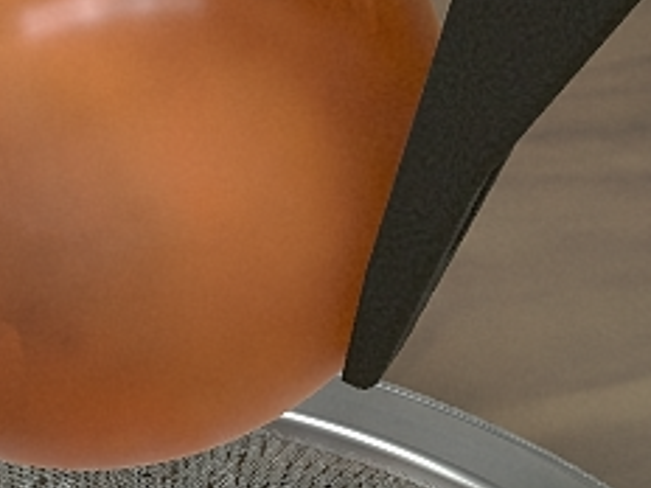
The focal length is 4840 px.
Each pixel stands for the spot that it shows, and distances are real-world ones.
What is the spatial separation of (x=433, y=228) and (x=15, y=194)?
4.2 centimetres

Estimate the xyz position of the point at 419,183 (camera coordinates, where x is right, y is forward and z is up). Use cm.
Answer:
(0.9, 48.6, 0.6)

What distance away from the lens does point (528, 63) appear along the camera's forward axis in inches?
18.54

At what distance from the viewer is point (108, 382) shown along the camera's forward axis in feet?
1.622

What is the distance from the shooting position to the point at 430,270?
49.4 cm

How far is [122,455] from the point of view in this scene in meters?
0.508

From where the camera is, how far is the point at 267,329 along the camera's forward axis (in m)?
0.496

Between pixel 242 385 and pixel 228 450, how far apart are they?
0.587ft

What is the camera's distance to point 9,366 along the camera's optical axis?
493mm

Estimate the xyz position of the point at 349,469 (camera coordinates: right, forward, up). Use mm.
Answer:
(3, 660, -31)

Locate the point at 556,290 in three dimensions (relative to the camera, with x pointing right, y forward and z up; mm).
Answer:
(33, 696, -7)

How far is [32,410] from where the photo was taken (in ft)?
1.635

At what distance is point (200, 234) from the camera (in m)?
0.487

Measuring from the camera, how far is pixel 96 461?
1.672ft
